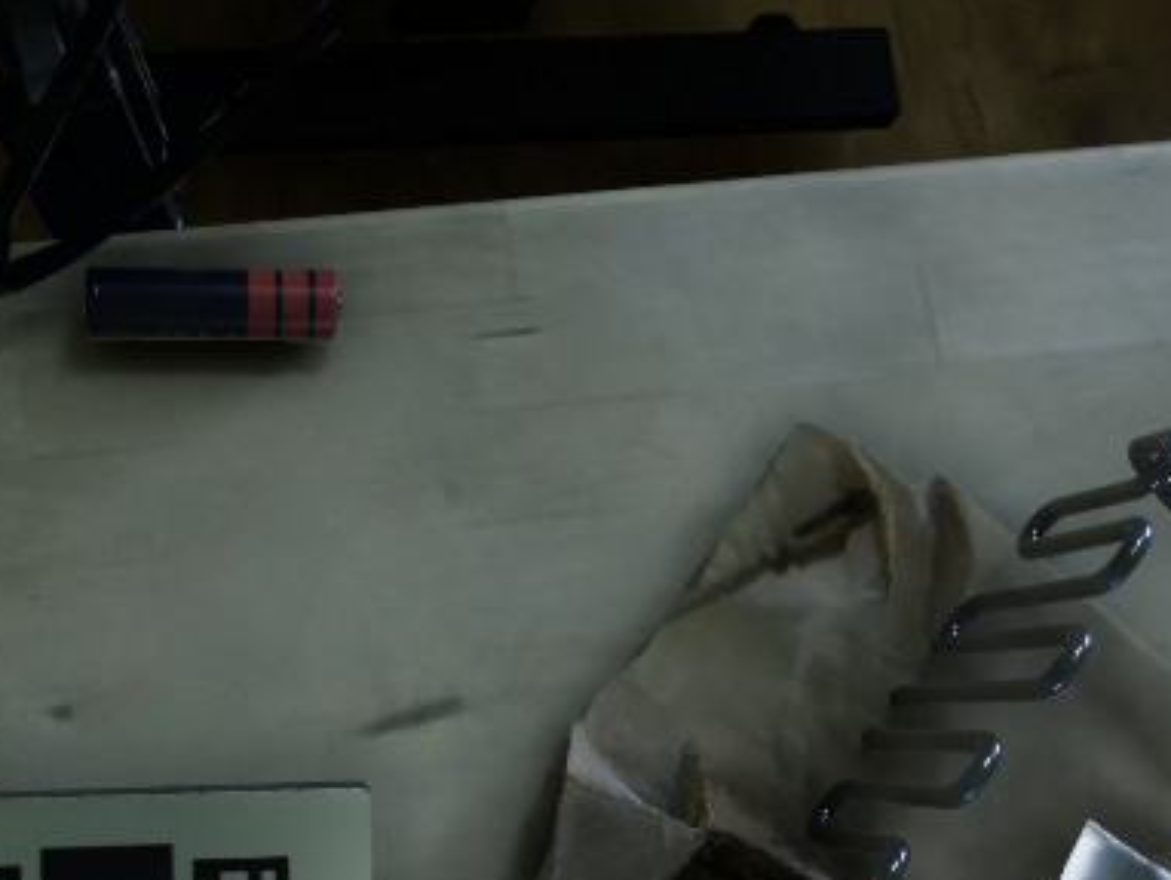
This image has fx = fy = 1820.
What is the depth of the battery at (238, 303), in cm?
35.2
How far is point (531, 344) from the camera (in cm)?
37.2
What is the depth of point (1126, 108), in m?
1.456
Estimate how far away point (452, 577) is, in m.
0.358
